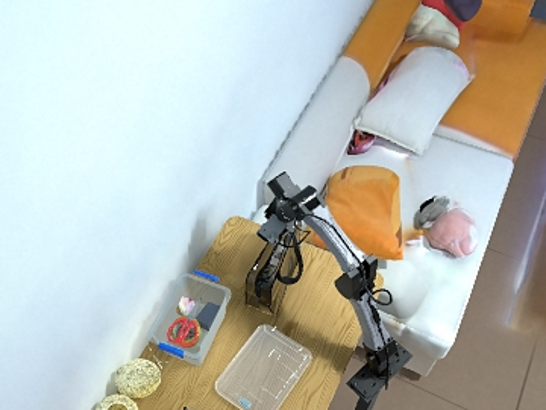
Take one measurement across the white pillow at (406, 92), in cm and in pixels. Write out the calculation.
True size ≈ 31.2 cm
Endpoints: (385, 78), (442, 116)
Apparent size = √((442 - 385)² + (116 - 78)²) = 69 px
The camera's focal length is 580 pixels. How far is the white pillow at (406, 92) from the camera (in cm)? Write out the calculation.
Depth = focal length · true size / apparent size = 580 · 31.2 / 69 = 262.3 cm
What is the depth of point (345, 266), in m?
1.481
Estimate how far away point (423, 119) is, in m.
2.596
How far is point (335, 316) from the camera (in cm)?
187.0
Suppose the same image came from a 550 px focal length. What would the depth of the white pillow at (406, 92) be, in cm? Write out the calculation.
Depth = focal length · true size / apparent size = 550 · 31.2 / 69 = 248.7 cm
